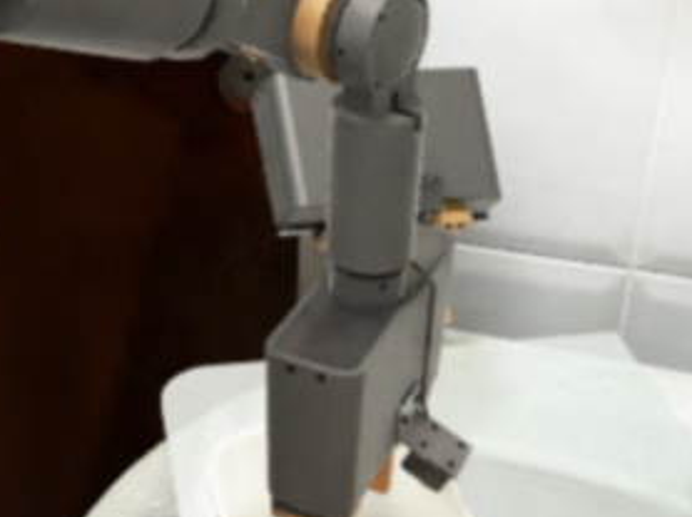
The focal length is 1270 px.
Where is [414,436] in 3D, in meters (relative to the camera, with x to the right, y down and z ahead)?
(0.033, 0.089, 0.654)

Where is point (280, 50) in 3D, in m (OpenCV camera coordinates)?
(-0.029, -0.090, 0.553)

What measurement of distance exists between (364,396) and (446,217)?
0.759 ft

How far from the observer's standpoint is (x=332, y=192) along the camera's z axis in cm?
59.1

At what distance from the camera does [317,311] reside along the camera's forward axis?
1.998 feet

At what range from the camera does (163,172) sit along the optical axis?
3.597 feet

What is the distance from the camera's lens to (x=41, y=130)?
1.105 m

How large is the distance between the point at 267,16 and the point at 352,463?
0.210m

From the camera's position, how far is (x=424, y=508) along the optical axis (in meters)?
0.787

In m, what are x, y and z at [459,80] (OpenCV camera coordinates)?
(0.071, -0.113, 0.817)

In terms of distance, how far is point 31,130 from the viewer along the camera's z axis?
1.107m

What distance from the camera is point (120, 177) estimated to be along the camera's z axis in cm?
111.0

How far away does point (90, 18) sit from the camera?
421mm

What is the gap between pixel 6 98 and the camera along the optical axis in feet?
3.597

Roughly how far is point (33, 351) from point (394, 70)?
0.779 meters
